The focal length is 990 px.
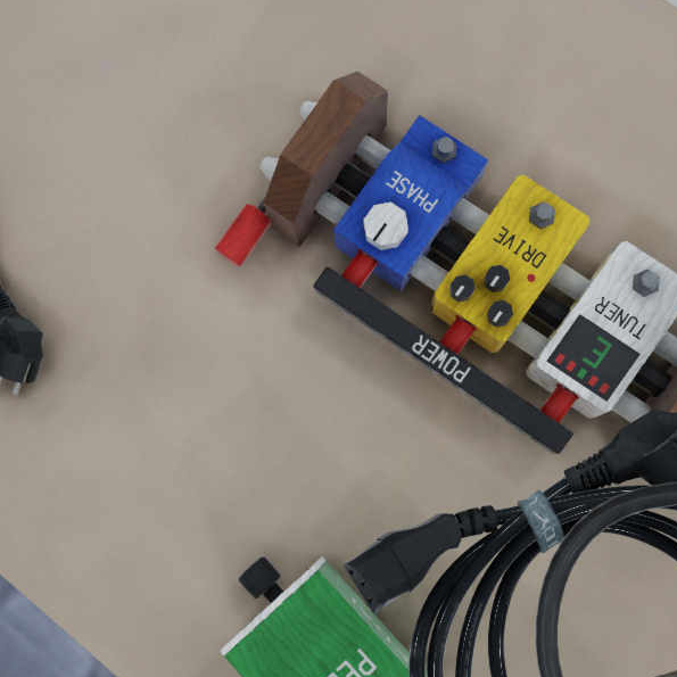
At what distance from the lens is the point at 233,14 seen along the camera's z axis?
0.723m

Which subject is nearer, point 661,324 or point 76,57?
point 661,324

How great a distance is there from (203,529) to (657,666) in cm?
31.1

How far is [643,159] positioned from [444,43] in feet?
0.520

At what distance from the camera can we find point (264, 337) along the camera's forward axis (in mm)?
683

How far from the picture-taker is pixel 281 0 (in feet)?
2.375

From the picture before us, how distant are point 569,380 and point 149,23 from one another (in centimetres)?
39.0

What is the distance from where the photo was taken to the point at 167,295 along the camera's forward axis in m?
0.690

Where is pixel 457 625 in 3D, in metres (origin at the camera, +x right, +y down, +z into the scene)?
(0.079, 0.190, 0.645)

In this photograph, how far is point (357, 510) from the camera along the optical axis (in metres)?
0.660

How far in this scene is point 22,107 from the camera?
2.353 feet

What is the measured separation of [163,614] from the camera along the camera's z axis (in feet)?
2.140

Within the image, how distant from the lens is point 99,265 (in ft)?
2.282

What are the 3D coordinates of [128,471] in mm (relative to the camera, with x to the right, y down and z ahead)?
(-146, 92, 670)

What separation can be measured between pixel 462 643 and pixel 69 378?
0.374 meters
